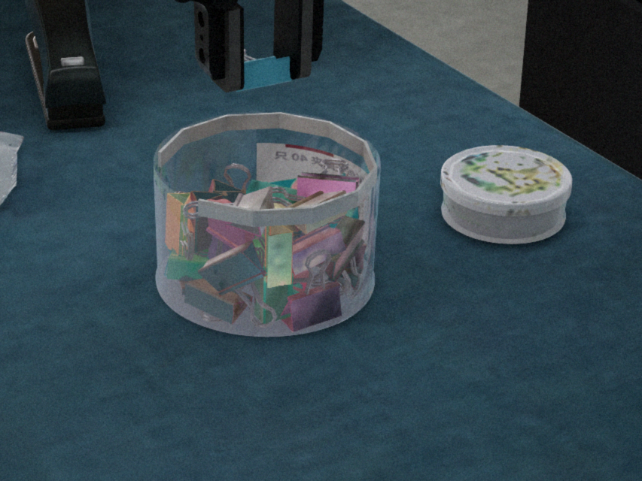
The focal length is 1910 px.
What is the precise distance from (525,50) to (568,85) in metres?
0.050

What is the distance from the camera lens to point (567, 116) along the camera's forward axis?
123.2cm

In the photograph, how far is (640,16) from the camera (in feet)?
3.743

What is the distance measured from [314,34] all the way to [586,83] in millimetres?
452

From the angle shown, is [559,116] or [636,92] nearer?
[636,92]

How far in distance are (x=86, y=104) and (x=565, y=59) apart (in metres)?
0.375

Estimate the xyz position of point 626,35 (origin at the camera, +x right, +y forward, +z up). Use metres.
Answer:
(0.185, 1.158, 0.124)

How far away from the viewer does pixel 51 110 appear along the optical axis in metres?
0.968

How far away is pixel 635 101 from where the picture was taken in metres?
1.164

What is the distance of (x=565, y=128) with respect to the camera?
1.237 m

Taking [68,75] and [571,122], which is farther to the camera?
[571,122]

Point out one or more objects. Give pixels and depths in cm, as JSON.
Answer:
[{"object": "black stapler", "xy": [78, 102], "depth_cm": 96.9}]

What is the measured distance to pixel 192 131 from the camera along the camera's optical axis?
846 mm

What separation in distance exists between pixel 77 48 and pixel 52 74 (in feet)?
0.072

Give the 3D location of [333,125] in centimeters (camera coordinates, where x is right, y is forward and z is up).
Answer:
(0.6, 85.1, 5.2)

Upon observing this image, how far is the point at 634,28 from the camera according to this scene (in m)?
1.149

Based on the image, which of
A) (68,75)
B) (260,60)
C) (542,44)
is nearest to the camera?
(260,60)

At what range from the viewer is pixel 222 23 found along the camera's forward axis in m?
0.764
